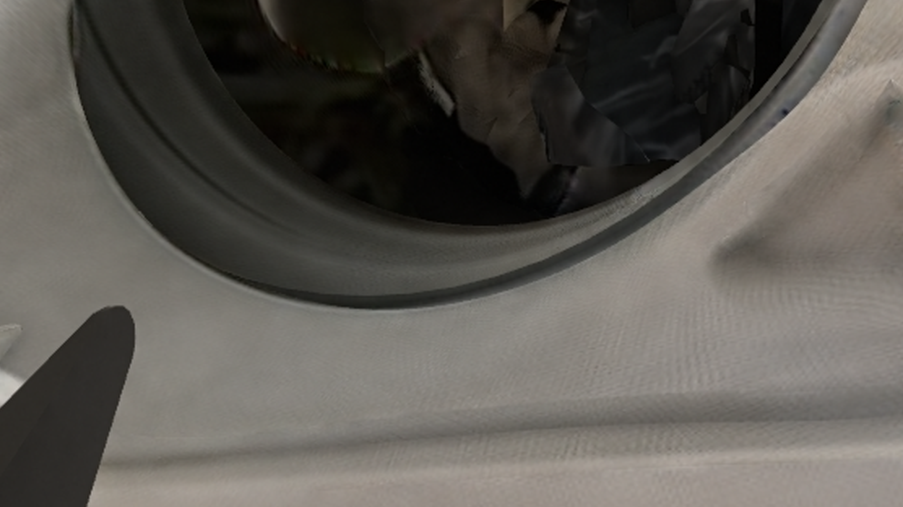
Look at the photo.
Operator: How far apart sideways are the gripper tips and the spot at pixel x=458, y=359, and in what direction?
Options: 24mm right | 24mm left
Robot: 24mm left
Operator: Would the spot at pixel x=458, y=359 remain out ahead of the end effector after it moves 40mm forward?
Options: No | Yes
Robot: Yes
